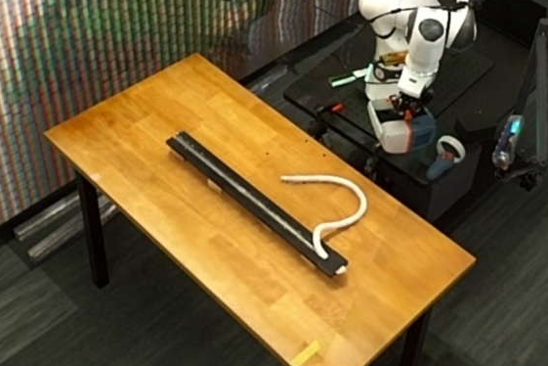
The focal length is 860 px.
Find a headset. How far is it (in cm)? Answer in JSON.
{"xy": [406, 131], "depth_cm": 242.6}
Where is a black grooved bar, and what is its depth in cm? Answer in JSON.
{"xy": [274, 216], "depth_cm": 237.9}
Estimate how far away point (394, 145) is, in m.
2.45
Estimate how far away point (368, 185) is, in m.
2.56
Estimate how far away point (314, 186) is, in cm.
254.0
